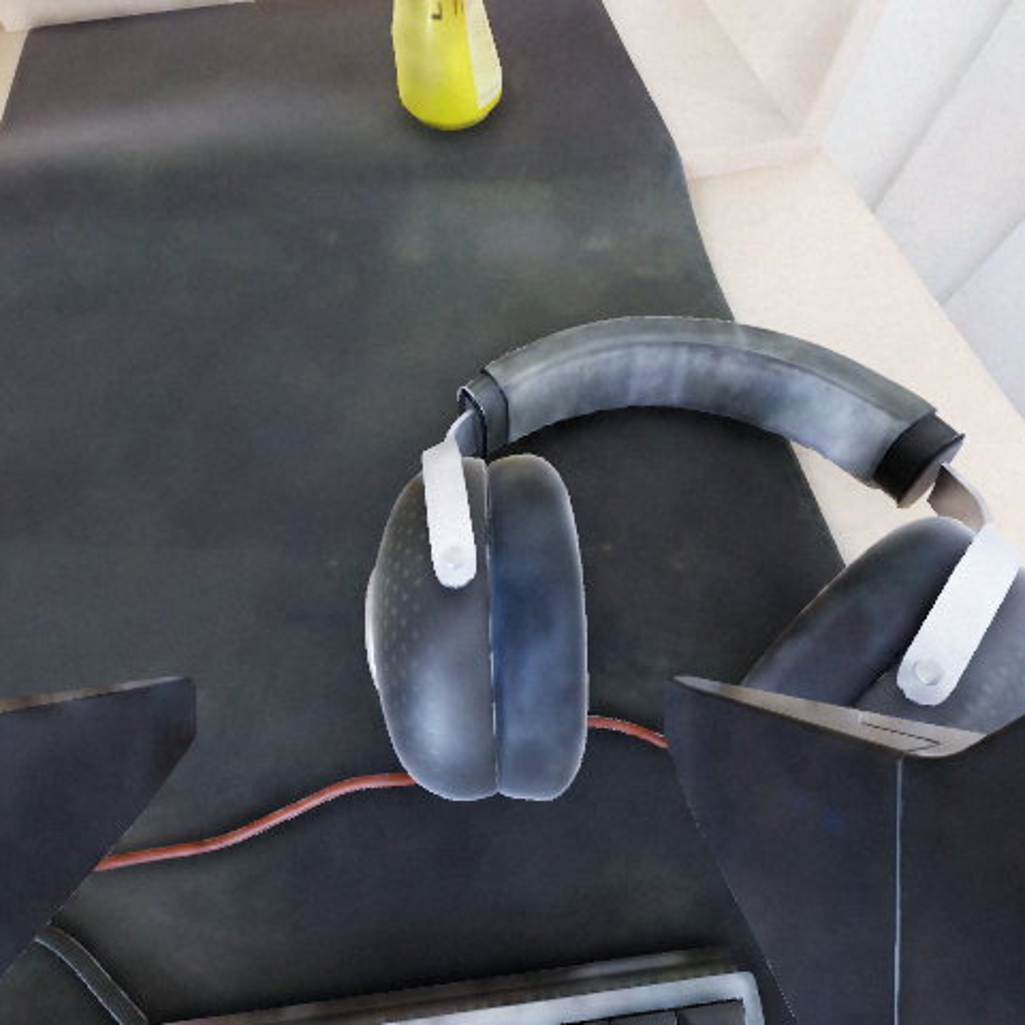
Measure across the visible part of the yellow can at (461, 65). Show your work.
Real span ≈ 5.9 cm
Edges: (397, 65), (499, 65)
Apparent span = 499 - 397 = 102 px
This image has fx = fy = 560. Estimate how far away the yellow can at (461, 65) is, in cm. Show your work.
Distance from the camera = focal length × real span / apparent span = 560 × 5.9 / 102 = 32.4 cm
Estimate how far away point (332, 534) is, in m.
0.25
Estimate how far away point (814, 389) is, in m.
0.23
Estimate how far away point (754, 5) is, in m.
0.36
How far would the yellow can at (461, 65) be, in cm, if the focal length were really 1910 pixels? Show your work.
Distance from the camera = focal length × real span / apparent span = 1910 × 5.9 / 102 = 110.5 cm
